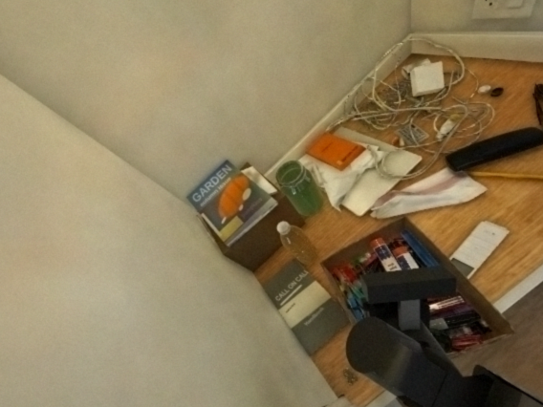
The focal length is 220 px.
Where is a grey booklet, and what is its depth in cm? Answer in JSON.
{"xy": [302, 298], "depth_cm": 57.8}
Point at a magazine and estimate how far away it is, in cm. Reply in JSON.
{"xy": [217, 193], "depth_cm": 64.8}
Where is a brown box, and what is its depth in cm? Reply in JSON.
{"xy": [252, 245], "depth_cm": 61.7}
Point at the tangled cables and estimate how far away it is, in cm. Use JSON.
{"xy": [395, 112], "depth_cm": 64.0}
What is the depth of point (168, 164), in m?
0.612
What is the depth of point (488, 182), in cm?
49.1
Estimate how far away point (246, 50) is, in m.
0.538
